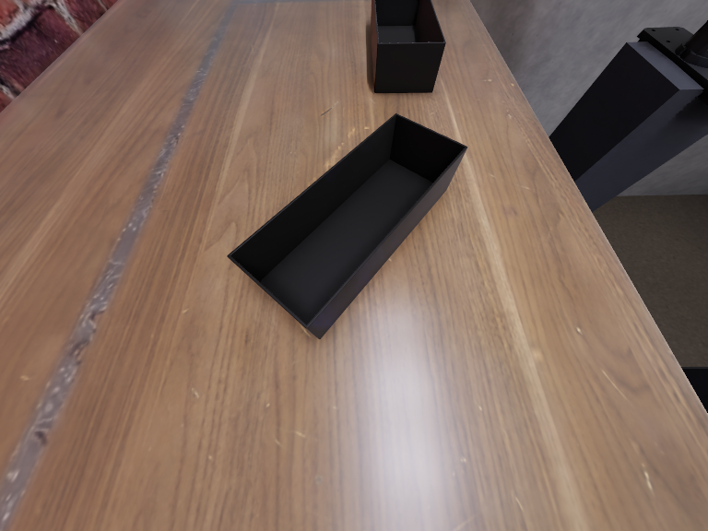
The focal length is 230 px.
Quick check: how far is the spot at (x=222, y=176) from the black box at (x=296, y=254)? I need it in millimeters.

141 mm

Estimate the distance from the camera to the black box at (x=296, y=254). I need it in millimeters.

211 mm

what's the real distance the spot at (x=324, y=440) to the spot at (x=411, y=56)
I need it in millimeters.

413 mm

Which sits in front relative to the camera, the spot at (x=411, y=56) or the spot at (x=324, y=440)?

The spot at (x=324, y=440)

Find the distance between the spot at (x=222, y=176) and the camera. I need it in millimeters.

258 mm

what depth is the spot at (x=182, y=285) at
I need it in millimeters.

202 mm

